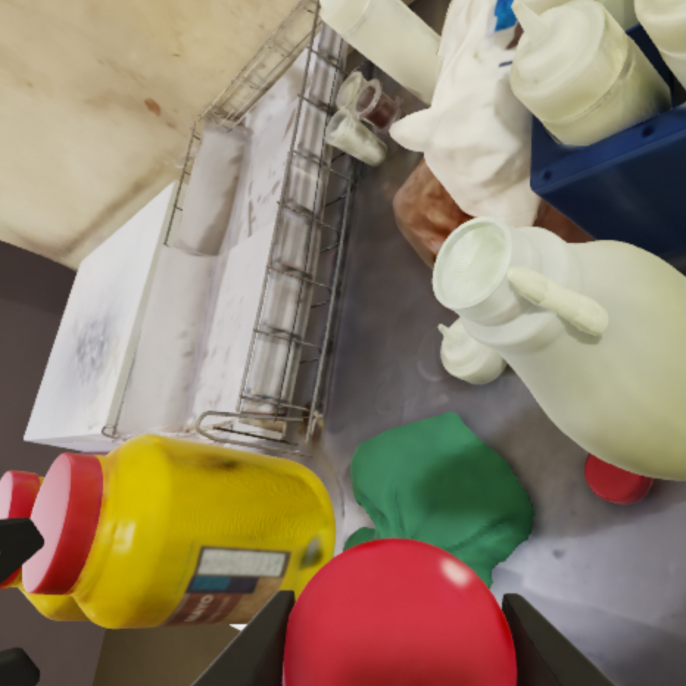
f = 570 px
The actual distance between point <414, 89> and the yellow jar at <162, 557> is close to 49.8 centimetres.
Out of the paper-lined wire tray at <190, 355> and the white sauce bottle at <610, 81>, the one further from the camera is the paper-lined wire tray.
Along the camera's viewing axis, the yellow jar at <162, 557> is 42.0 centimetres out.
The image puts point <644, 499> at a depth of 34.0 centimetres.
